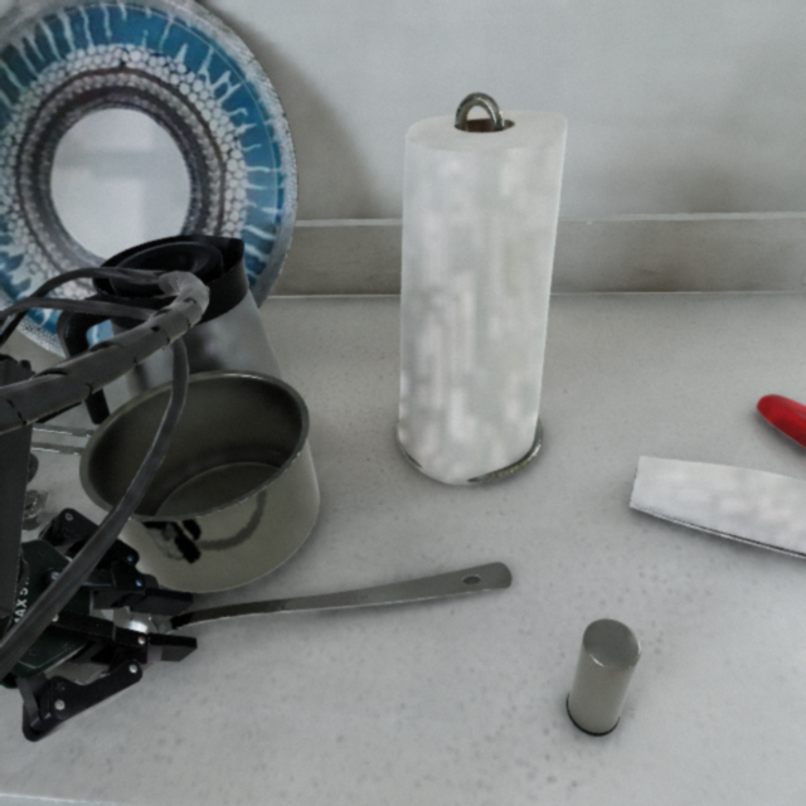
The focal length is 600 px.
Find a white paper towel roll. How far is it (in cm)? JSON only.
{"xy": [475, 218], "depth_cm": 40.7}
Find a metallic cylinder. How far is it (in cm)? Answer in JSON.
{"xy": [615, 670], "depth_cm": 32.6}
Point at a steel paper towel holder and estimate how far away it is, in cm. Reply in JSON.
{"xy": [477, 100], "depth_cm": 41.2}
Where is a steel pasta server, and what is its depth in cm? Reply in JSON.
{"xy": [417, 592], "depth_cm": 45.4}
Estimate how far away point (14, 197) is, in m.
0.715
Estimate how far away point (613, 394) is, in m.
0.641
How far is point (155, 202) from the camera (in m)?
0.699
